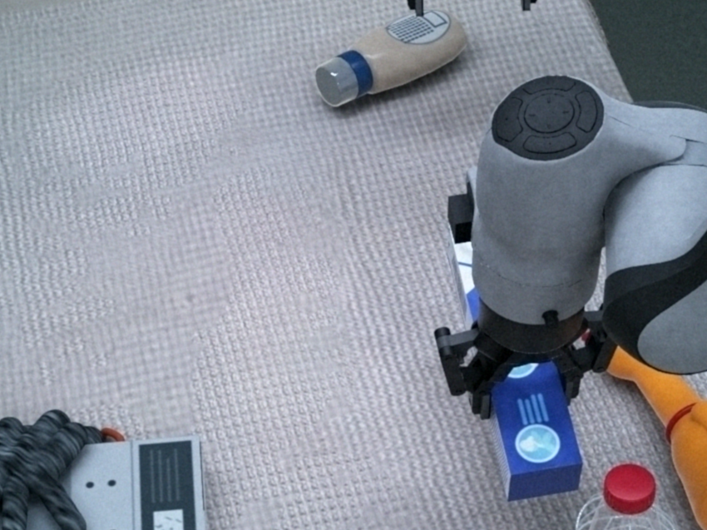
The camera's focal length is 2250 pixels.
Operator: which one is more distant the cream bottle located at (x=422, y=50) or the spot at pixel (x=639, y=422)
Robot: The cream bottle located at (x=422, y=50)
Operator: Report the depth value at the spot at pixel (x=194, y=74). [cm] Say it as you would aloud.
Robot: Two hundred thirteen centimetres
Operator: the depth at the spot at pixel (x=76, y=225) in cm? Say it as you would aloud.
Robot: One hundred ninety-eight centimetres
Operator: If I'm looking through this camera, how far away is the spot at pixel (x=338, y=205) in cm? Say it as you would aloud.
Robot: One hundred ninety-nine centimetres
Operator: Roughly how far is the spot at pixel (x=166, y=124) from the cream bottle located at (x=422, y=50) in the actual scene in cm? Say it as you would aloud.
Robot: Twenty-five centimetres
Operator: Estimate the extra distance from the camera to the spot at pixel (x=651, y=2) compared with the spot at pixel (x=166, y=124). [cm] Say it as you would aloud.
Robot: One hundred twenty-nine centimetres
